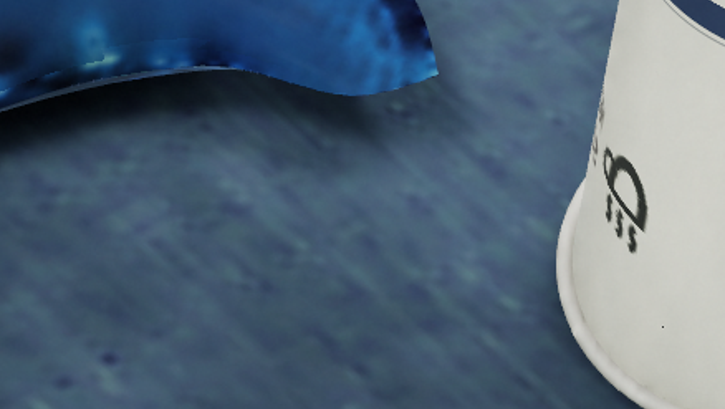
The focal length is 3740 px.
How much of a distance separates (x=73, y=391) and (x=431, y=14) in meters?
0.097

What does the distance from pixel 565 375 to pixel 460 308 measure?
0.020 metres

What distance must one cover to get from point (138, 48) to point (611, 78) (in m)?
0.086

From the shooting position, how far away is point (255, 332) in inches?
22.20

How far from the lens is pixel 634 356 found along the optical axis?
1.804 ft

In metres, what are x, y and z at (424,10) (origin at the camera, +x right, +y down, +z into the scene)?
(0.010, -0.032, 0.612)

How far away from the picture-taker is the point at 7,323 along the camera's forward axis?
0.566m

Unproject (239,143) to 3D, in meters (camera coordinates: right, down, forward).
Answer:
(-0.019, -0.010, 0.592)

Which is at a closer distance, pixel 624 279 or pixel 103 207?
pixel 624 279

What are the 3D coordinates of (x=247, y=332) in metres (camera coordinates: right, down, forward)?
(-0.017, 0.019, 0.564)

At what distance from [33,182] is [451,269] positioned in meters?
0.068

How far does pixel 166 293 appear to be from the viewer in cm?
57.0

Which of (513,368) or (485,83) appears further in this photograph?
(485,83)

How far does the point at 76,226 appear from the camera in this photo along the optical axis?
580mm

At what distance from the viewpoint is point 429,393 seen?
555mm

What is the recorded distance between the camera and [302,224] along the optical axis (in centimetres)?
57.9

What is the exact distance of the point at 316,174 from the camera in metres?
0.587

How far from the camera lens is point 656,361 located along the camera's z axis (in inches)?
21.52

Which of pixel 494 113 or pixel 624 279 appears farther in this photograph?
pixel 494 113

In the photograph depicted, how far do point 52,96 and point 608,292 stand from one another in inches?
3.87

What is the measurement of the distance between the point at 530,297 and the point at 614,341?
0.020 m
